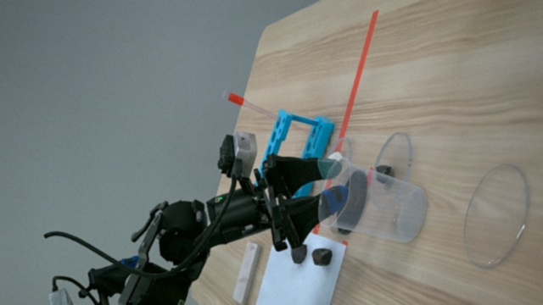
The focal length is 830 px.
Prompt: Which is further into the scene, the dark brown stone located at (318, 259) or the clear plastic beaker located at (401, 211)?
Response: The dark brown stone.

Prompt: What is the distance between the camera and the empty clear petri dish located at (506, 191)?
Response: Roughly 72 cm.

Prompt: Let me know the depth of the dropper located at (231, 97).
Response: I'd estimate 118 cm.

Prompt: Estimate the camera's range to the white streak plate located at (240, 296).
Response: About 137 cm from the camera.

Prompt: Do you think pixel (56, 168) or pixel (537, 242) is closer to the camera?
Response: Pretty sure it's pixel (537, 242).

